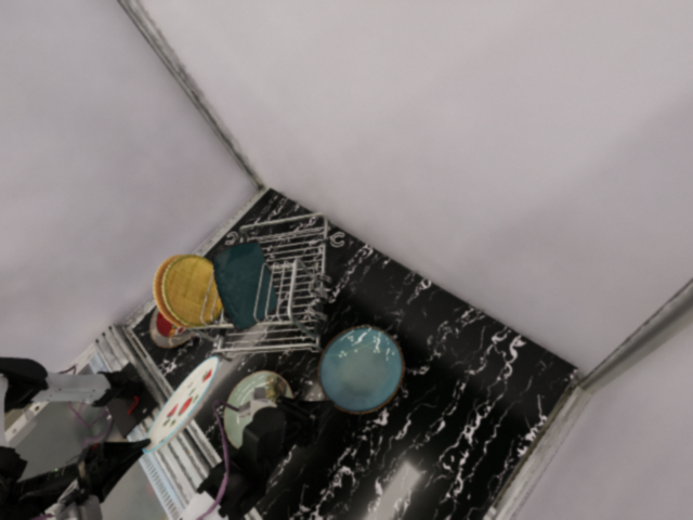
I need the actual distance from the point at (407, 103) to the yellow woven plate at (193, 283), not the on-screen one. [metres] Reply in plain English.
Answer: I get 0.66 m.
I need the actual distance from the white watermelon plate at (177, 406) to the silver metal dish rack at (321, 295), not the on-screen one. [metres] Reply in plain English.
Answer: I get 0.42 m.
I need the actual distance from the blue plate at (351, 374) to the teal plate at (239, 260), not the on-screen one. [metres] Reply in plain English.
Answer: I get 0.39 m.
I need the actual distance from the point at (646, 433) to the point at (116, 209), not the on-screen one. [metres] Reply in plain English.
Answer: I get 1.28 m.
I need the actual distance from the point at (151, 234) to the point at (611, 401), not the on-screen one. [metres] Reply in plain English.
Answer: I get 1.29 m.
